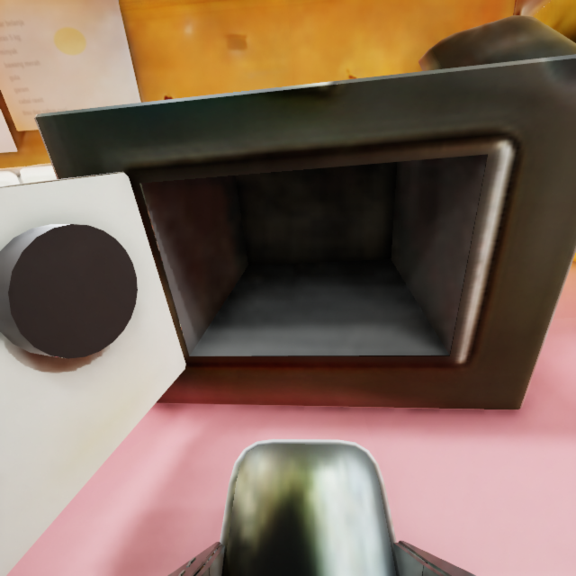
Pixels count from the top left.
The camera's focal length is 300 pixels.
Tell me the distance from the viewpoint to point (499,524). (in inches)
About 4.5 in
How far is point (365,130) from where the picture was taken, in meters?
About 0.108 m
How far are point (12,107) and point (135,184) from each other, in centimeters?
About 60.5 cm
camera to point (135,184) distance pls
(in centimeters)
About 12.5 cm
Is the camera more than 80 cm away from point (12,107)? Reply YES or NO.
NO
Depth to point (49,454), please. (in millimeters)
About 94 mm
